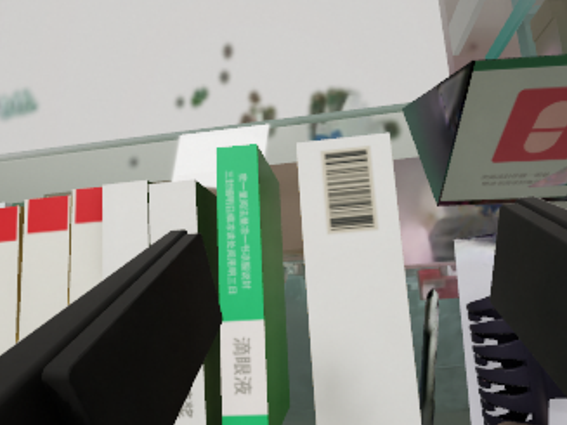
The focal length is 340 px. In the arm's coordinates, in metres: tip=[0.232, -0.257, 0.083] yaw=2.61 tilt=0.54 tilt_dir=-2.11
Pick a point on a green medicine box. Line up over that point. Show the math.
Green medicine box: pixel (247, 202)
Going straight down, the gripper lands at: (346, 278)
Error right in the picture ~ -0.045 m
Error up in the picture ~ 0.044 m
Picture right, in the arm's axes = (cos(yaw), sin(yaw)) = (cos(2.61), sin(2.61)) = (-0.862, 0.507)
Picture up, in the arm's axes = (-sin(yaw), cos(yaw)) = (-0.507, -0.862)
Move = error right * picture right + error up * picture up = -0.045 * (-0.862, 0.507) + 0.044 * (-0.507, -0.862) = (0.016, -0.061) m
Target = tip + move = (0.232, -0.257) + (0.016, -0.061) = (0.248, -0.318) m
Distance to move = sqrt(0.016**2 + (-0.061)**2) = 0.063 m
Lined up before moving (within 0.02 m)? 0.063 >= 0.02, so no
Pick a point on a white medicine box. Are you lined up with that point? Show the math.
White medicine box: pixel (361, 366)
Going straight down, the gripper lands at: (346, 278)
Error right in the picture ~ 0.003 m
Error up in the picture ~ -0.032 m
Picture right, in the arm's axes = (cos(yaw), sin(yaw)) = (cos(2.61), sin(2.61)) = (-0.862, 0.507)
Picture up, in the arm's axes = (-sin(yaw), cos(yaw)) = (-0.507, -0.862)
Move = error right * picture right + error up * picture up = 0.003 * (-0.862, 0.507) + (-0.032) * (-0.507, -0.862) = (0.014, 0.029) m
Target = tip + move = (0.232, -0.257) + (0.014, 0.029) = (0.246, -0.228) m
Distance to move = sqrt(0.014**2 + 0.029**2) = 0.032 m
Lined up (within 0.02 m)? 0.032 >= 0.02, so no
